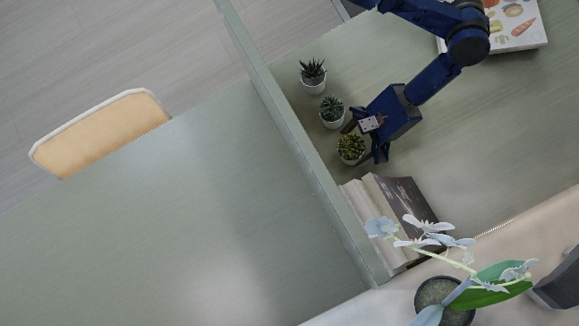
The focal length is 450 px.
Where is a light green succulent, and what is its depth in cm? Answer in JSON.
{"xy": [349, 144], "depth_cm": 94.7}
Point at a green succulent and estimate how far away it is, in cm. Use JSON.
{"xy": [331, 115], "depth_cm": 98.9}
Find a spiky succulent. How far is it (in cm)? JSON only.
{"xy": [315, 77], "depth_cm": 102.3}
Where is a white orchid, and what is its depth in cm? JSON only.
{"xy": [436, 295], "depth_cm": 66.6}
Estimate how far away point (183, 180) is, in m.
1.099
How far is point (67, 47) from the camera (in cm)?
219.3
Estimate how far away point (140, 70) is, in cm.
207.3
